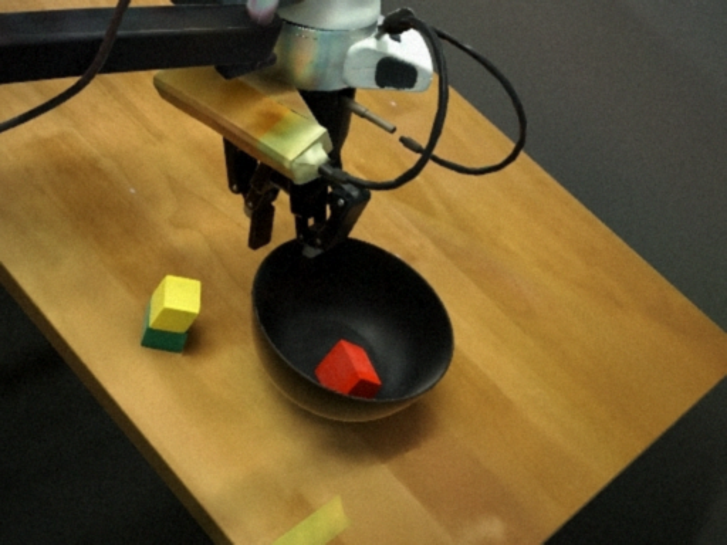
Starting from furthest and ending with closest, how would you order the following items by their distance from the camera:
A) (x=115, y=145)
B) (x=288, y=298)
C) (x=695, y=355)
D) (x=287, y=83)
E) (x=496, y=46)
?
(x=496, y=46)
(x=695, y=355)
(x=115, y=145)
(x=288, y=298)
(x=287, y=83)

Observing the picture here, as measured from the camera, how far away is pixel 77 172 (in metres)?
0.944

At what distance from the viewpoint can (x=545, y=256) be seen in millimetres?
1102

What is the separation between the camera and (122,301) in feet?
2.837

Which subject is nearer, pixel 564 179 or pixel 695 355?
pixel 695 355

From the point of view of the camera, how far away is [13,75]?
1.435 ft

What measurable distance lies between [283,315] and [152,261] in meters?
0.120

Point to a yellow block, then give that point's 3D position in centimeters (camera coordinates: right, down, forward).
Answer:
[173,291], at (-14.6, 1.5, 82.3)

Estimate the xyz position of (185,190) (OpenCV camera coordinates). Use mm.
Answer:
(-163, -75, 977)

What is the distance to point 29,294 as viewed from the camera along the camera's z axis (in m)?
0.836

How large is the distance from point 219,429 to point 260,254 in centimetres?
19.6

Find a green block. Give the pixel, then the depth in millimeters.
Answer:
(156, 338), 836 millimeters

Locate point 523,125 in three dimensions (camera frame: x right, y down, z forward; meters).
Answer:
(0.103, -0.094, 0.687)

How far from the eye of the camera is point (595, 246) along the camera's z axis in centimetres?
114.5

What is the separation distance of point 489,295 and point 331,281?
17.9 cm

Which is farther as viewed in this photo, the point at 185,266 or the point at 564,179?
the point at 564,179

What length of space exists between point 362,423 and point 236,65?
41.5 cm

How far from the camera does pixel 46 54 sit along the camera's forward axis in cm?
43.9

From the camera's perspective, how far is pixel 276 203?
3.311ft
